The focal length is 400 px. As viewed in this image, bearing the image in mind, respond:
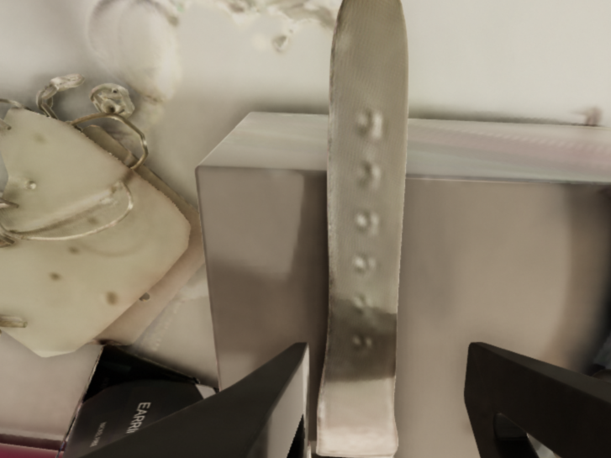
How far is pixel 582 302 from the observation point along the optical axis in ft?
0.279

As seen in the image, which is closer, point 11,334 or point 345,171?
point 345,171

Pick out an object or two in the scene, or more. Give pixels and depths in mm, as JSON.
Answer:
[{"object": "cream card", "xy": [70, 229], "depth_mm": 134}, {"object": "wristwatch", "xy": [376, 109], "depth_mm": 67}]

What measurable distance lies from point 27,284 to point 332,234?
0.128 metres

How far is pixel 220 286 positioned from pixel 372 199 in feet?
0.127

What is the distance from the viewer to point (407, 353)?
0.094 meters

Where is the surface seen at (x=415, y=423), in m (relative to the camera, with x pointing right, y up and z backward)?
(0.030, -0.053, -0.105)

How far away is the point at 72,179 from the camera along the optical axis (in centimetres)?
12.6

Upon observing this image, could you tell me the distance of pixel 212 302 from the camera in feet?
0.295

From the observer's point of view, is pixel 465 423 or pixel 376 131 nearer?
pixel 376 131

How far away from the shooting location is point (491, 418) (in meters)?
0.069

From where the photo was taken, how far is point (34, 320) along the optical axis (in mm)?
158

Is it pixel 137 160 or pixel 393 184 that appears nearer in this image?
pixel 393 184

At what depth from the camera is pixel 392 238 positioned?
7.7 centimetres

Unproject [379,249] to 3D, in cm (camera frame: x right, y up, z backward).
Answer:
(1.5, -0.4, -7.8)

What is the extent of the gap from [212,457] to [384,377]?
0.066m

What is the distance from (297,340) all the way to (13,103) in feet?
0.366

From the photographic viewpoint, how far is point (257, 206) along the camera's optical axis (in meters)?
0.079
